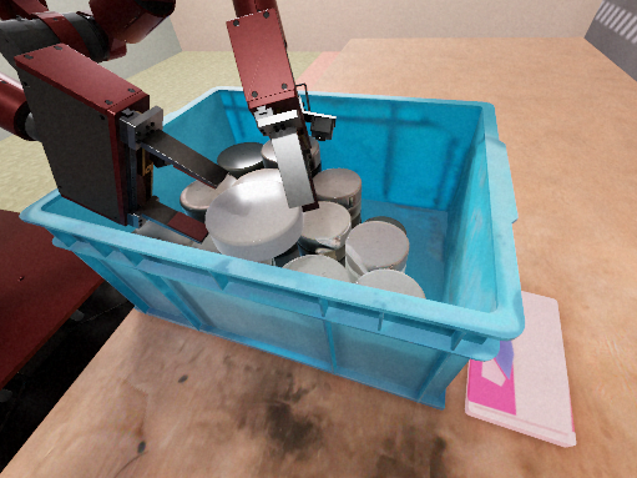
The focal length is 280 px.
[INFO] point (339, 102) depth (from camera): 53.6 centimeters
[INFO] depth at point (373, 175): 62.3 centimeters
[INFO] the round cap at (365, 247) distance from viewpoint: 41.3 centimeters
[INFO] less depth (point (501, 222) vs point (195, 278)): point (501, 222)
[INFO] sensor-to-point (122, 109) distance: 23.2 centimeters
